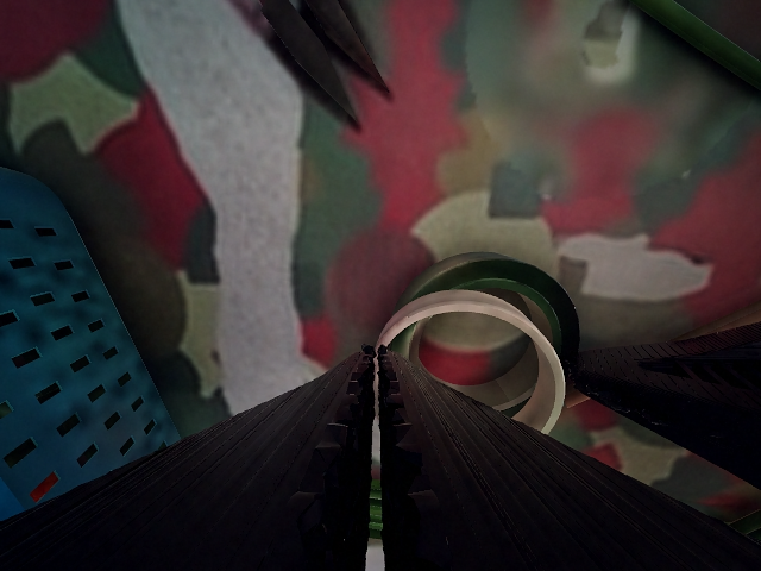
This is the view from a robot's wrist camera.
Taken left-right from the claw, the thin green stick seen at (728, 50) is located 96 mm right.
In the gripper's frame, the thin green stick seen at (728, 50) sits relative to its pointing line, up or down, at 87 mm up.
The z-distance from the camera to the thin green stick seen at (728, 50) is 74 mm.
